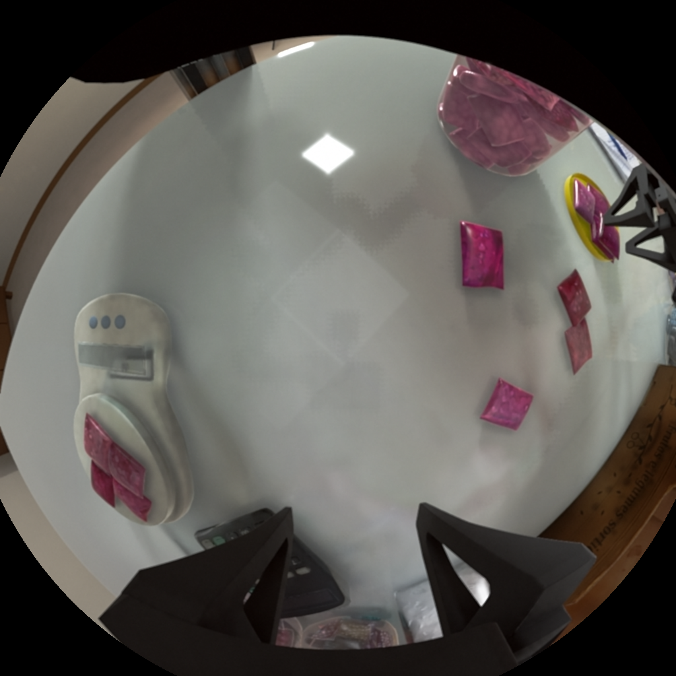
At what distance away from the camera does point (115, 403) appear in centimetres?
15.4

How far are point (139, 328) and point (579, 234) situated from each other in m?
0.437

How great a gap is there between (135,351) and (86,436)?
102 millimetres

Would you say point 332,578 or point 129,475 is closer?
point 129,475

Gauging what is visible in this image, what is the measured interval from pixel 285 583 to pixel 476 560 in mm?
71

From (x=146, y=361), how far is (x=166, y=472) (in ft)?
0.303

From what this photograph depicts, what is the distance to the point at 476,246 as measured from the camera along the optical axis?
172 mm

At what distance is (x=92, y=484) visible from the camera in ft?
0.467

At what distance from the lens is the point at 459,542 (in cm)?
5.5

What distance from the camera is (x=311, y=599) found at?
6.77 inches

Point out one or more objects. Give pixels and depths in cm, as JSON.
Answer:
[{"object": "pinkish-red packet", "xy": [579, 344], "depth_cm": 17.3}, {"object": "magenta packet", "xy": [482, 256], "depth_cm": 17.2}]

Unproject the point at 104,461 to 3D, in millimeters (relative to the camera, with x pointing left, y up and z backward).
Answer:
(205, -109, -141)

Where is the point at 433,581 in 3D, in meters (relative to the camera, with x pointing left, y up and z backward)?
(-0.036, -0.093, -0.062)

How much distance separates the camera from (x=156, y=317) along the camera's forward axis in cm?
16.6

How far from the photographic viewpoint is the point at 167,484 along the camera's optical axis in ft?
0.510

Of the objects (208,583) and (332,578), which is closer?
(208,583)

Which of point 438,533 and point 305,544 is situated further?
point 305,544

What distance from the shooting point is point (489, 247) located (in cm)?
17.1
